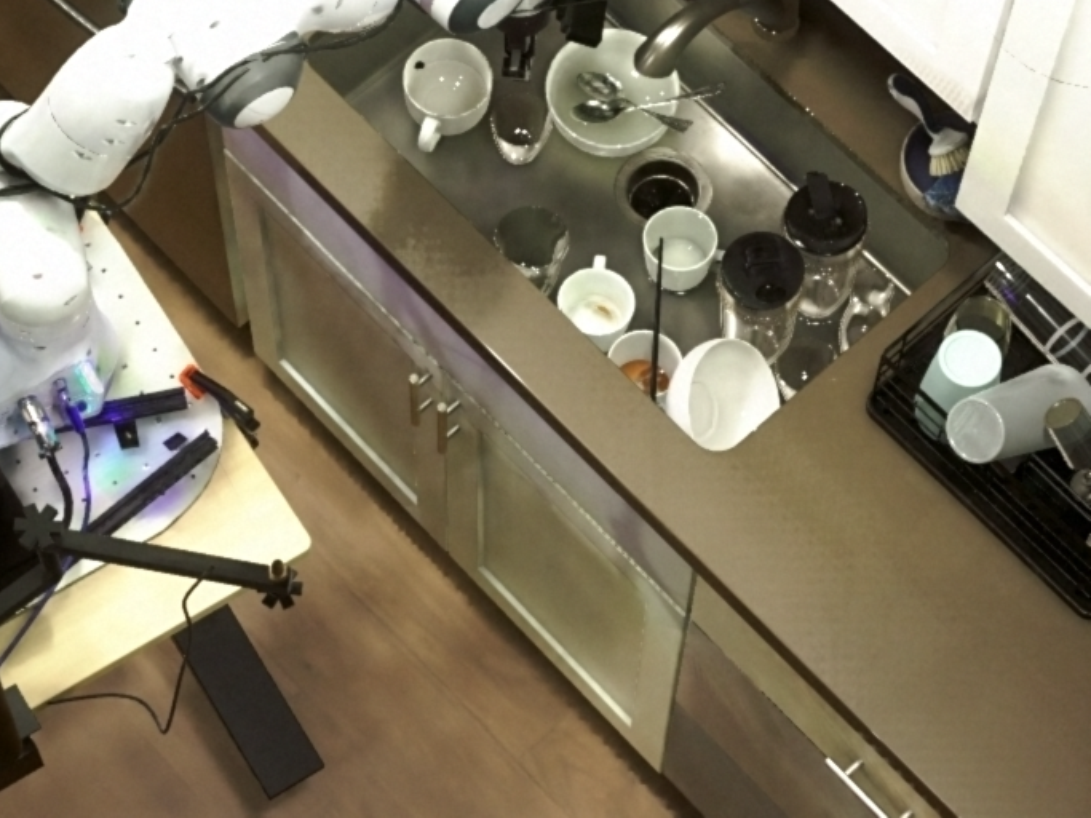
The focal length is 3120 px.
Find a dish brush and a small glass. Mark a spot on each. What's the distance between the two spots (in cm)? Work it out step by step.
Dish brush: at (954, 144), depth ≈ 357.3 cm
Small glass: at (529, 120), depth ≈ 385.8 cm
Difference across the image ≈ 48.2 cm
Depth difference = 385.8 − 357.3 = 28.5 cm
Distance = √(difference across the image² + depth difference²) = √(48.2² + 28.5²) = 56.0 cm
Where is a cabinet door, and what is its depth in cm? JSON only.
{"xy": [615, 647], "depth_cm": 394.5}
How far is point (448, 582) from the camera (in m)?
4.376
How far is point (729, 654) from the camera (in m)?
3.565
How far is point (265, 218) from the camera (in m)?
3.970
